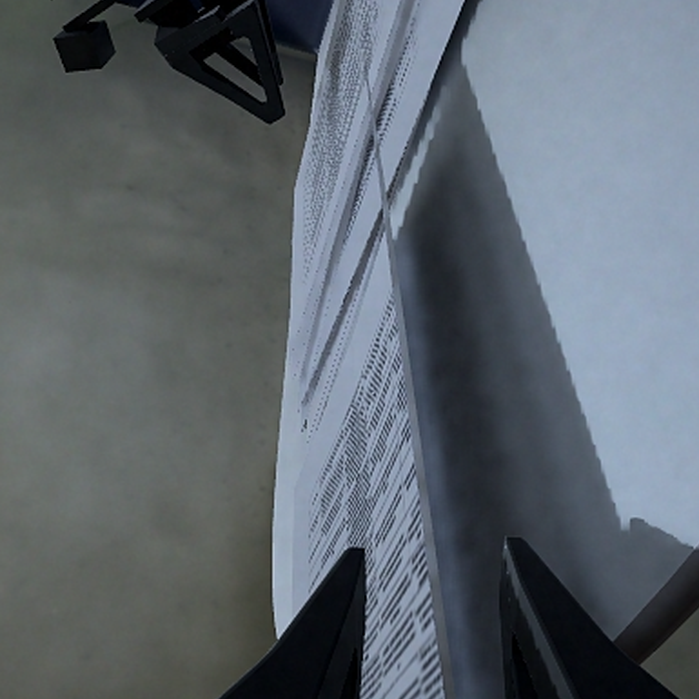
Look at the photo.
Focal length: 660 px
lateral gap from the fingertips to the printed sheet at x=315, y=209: 3.3 in left
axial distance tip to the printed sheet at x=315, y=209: 15.1 in
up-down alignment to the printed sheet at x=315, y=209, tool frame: 1.3 in down
